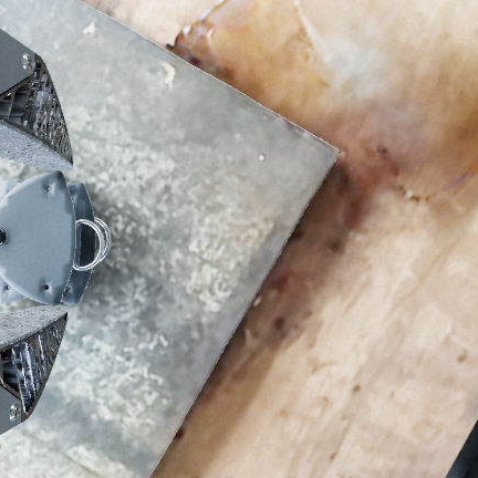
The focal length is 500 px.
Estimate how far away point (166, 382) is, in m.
0.222
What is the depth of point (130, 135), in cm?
22.4
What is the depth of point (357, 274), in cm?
23.3
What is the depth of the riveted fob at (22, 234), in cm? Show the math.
Physical size ≈ 4.7 cm
Opposite edges: (0, 273), (59, 170)
Size in pixels = √((59 - 0)² + (273 - 170)²) = 119 px
Depth = focal length · physical size / size in pixels = 500 · 4.7 / 119 = 19.7 cm
